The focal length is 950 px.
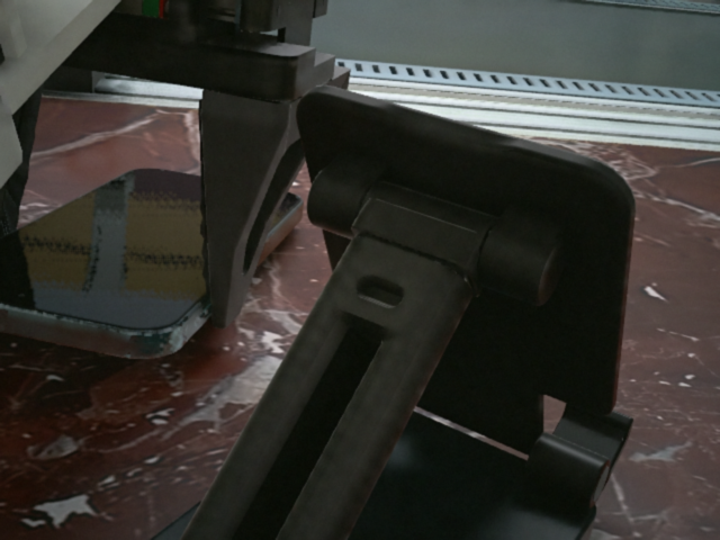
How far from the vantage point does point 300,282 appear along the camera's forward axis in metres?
0.33

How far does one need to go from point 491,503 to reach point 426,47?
0.54 meters

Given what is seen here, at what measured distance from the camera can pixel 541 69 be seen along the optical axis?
0.69m

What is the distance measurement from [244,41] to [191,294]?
73 mm

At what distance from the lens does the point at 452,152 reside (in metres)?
0.17

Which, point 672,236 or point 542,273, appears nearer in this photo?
point 542,273

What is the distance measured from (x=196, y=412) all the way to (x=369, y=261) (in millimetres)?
103

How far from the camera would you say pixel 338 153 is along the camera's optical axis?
7.45 inches

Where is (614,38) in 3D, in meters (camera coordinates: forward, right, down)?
(0.818, 0.219, -0.198)

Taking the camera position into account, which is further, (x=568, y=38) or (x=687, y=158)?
(x=568, y=38)

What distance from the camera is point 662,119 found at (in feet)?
1.86

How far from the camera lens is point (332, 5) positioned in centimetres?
82.5

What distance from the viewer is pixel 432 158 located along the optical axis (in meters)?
0.17

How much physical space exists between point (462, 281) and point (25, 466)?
12.4cm

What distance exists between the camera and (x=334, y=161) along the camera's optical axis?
0.18 meters

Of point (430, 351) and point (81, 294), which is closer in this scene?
point (430, 351)

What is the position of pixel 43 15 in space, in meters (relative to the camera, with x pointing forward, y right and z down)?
(0.190, -0.063, -0.051)

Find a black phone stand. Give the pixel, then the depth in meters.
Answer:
[437,233], 0.169 meters
